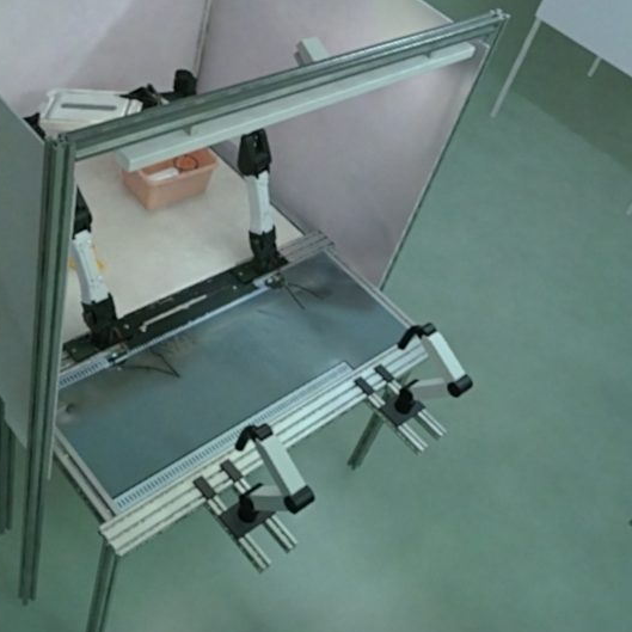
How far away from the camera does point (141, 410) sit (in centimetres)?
228.6

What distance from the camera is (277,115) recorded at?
69.19 inches

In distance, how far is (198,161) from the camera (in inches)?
115.88

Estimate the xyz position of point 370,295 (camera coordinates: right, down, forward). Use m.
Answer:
(0.180, -0.067, 2.828)

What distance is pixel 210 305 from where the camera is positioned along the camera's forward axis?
102.76 inches

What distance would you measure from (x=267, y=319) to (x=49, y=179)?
123.2 centimetres

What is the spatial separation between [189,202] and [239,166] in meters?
0.425

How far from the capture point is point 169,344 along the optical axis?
246.1 centimetres

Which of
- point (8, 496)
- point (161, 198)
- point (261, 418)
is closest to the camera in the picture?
point (261, 418)

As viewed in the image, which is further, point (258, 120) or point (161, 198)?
point (161, 198)

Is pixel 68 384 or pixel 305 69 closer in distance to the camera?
pixel 305 69

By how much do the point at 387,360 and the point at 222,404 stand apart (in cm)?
56.5

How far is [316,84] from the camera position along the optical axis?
70.67 inches

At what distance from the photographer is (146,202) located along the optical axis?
2794 mm

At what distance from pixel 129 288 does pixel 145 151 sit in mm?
1073

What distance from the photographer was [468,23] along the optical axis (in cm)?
214.2

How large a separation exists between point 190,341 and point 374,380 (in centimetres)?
56.0

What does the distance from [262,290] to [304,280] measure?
0.527ft

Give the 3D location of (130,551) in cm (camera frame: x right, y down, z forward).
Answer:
(-43.9, 55.8, 204.5)

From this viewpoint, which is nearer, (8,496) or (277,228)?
(8,496)

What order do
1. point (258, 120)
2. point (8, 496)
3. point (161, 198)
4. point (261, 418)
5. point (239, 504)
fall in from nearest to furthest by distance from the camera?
point (258, 120) < point (239, 504) < point (261, 418) < point (8, 496) < point (161, 198)

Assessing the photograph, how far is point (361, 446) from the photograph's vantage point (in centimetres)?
320.9

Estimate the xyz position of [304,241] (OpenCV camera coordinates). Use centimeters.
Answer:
(-4.0, -25.3, 292.1)
